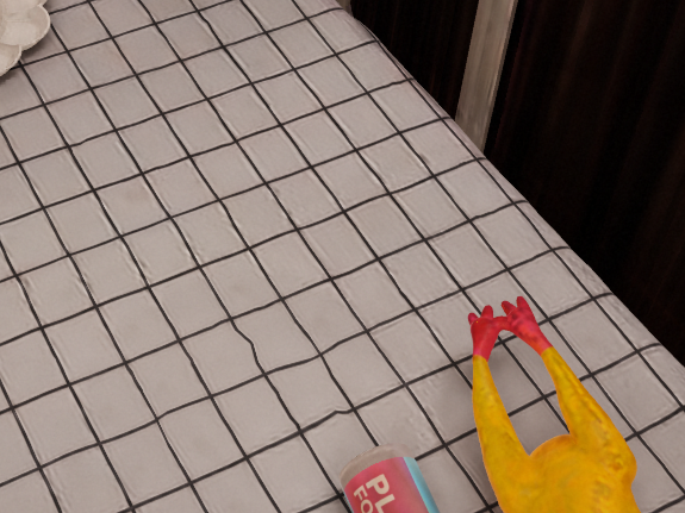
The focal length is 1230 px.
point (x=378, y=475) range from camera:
28.1 inches
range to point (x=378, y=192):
35.4 inches
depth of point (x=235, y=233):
34.0 inches
